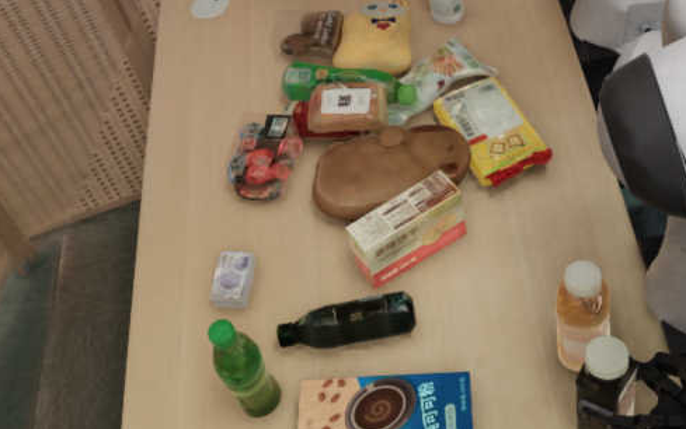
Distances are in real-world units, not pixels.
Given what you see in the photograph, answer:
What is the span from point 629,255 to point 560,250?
0.282 feet

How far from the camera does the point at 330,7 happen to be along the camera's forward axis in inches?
64.44

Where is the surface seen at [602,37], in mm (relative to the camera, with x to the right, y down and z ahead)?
(389, -266, 1431)

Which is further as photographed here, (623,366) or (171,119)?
(171,119)

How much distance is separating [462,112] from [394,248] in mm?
265

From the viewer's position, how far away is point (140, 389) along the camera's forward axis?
1249 mm

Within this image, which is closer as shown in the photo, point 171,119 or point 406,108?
point 406,108

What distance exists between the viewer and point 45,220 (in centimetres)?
232.4

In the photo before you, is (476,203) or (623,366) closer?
(623,366)

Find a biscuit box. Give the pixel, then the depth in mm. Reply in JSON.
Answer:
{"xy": [421, 213], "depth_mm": 1217}

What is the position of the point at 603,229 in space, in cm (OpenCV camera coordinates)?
(34.6, 2.0, 126.6)

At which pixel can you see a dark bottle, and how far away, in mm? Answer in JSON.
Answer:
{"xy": [337, 334], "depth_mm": 1192}

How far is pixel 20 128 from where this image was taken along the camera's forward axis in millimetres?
2102

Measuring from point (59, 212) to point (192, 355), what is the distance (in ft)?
3.91

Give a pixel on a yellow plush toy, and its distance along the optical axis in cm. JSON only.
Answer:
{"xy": [387, 52], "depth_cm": 145.9}

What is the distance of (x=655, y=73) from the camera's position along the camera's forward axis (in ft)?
1.97

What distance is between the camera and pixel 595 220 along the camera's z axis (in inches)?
50.26

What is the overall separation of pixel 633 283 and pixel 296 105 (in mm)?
553

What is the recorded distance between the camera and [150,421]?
121.7 cm

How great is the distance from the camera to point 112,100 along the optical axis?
2.17 m
